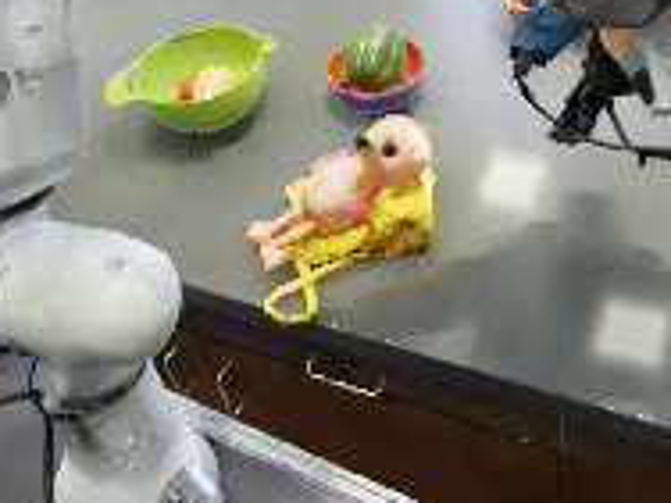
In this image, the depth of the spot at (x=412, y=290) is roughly 100 centimeters.
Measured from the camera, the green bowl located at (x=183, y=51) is 130 centimeters away.
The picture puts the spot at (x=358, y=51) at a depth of 119 centimeters.
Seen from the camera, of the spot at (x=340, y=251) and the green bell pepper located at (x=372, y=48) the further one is the green bell pepper located at (x=372, y=48).
